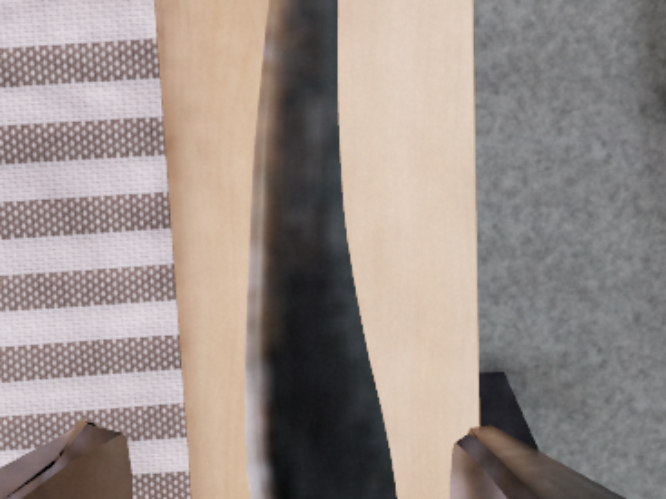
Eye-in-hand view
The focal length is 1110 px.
Where along the depth axis is the table knife at (302, 316), counting from the camera in cm? Reply in plain English.
14.0 cm from the camera.
Estimate how far from the lens point (120, 136) is. Use cm. Reply in plain English.
Point (120, 136) sits about 32.2 cm away.
Is the distance from the camera to point (282, 469) greater than the distance to point (215, 227)?
Nope
What distance is point (48, 362) from the camera at in cm? Reply in plain English.
Depth: 34.2 cm.
Of point (342, 218) and point (463, 97), which sits deeper in the scene? Reply in plain English.
I'd go with point (463, 97).
Report the depth value at point (64, 476). Use cm. Reply in plain English.
I'd say 9.4 cm.
What distance separates the table knife at (302, 316) from point (64, 476) in cm? Reply in plain English.
Around 5.1 cm.
